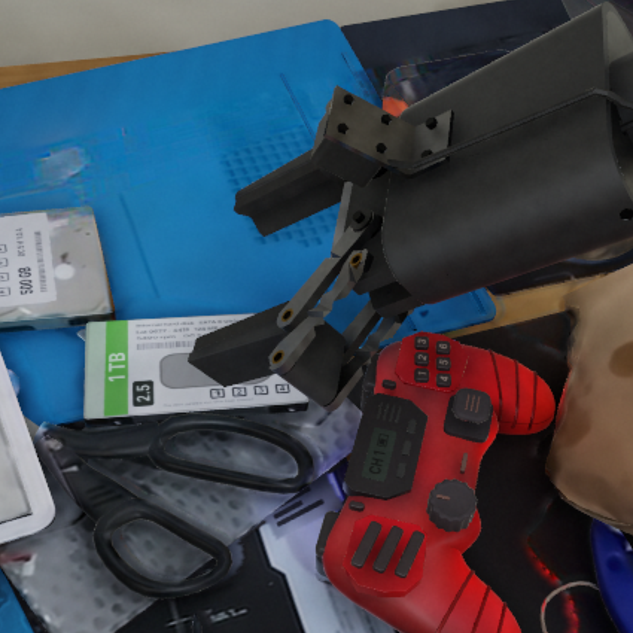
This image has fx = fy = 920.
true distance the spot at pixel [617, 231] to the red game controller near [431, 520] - 6.5 inches
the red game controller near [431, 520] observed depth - 15.8 inches
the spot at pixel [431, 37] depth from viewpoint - 26.8 inches
